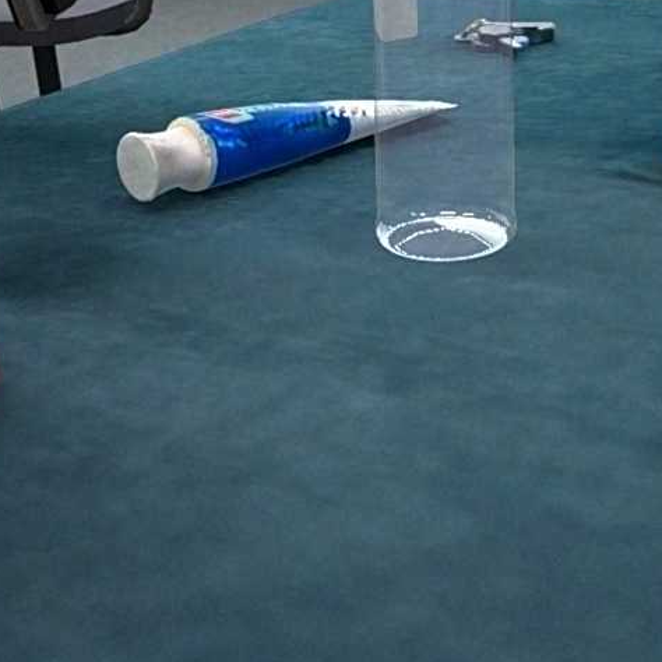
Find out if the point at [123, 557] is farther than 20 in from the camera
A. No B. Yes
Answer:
A
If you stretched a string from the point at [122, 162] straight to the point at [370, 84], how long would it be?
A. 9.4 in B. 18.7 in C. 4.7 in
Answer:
A
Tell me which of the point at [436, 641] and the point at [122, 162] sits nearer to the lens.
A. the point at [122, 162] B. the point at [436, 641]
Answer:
B
